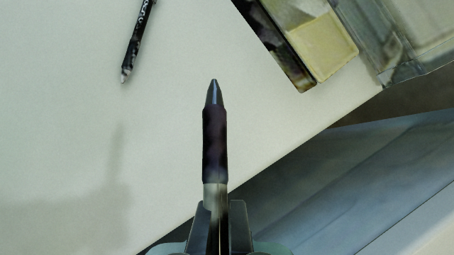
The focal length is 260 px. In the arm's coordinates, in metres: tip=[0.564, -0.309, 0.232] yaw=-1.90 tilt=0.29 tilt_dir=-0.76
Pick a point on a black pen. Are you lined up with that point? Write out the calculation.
Black pen: at (144, 8)
Spot straight below the gripper: (205, 180)
Gap right in the image ~ -0.066 m
Gap up in the image ~ 0.179 m
Image right, in the arm's axes = (cos(yaw), sin(yaw)) = (cos(-1.90), sin(-1.90)) = (-0.323, -0.946)
Image up, in the arm's axes = (-sin(yaw), cos(yaw)) = (0.946, -0.323)
Move = gap right * image right + gap up * image up = -0.066 * (-0.323, -0.946) + 0.179 * (0.946, -0.323) = (0.191, 0.005) m
New position = tip + move = (0.564, -0.309) + (0.191, 0.005) = (0.755, -0.304) m
Length of the move = sqrt(0.191**2 + 0.005**2) = 0.191 m
Lined up (within 0.02 m)? 0.191 >= 0.02, so no
